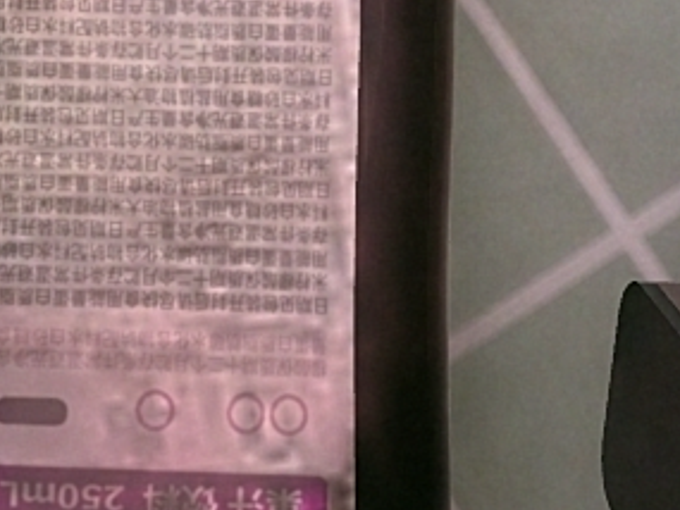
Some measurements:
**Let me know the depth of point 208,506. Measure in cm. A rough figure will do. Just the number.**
16

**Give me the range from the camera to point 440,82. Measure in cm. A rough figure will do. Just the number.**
17

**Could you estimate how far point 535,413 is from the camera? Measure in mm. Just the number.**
207

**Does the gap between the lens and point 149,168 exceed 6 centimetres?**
Yes.

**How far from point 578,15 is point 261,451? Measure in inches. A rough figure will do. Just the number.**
3

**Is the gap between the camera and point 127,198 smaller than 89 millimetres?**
No.

